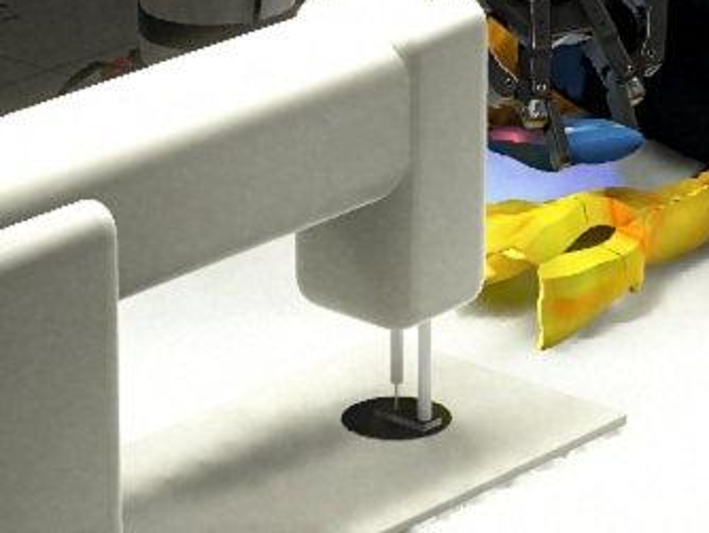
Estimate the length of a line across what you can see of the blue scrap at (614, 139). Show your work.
Actual size ≈ 4.3 cm
Endpoints: (569, 143), (642, 137)
Size in the image = √((642 − 569)² + (143 − 137)²) = 73 px
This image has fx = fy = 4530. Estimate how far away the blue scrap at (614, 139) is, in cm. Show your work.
Distance = focal length × actual size / size in the image = 4530 × 4.3 / 73 = 266.8 cm
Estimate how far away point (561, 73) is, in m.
2.926
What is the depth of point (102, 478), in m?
2.181
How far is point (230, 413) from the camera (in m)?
2.447
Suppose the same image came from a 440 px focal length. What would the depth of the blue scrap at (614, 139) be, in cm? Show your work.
Distance = focal length × actual size / size in the image = 440 × 4.3 / 73 = 25.9 cm
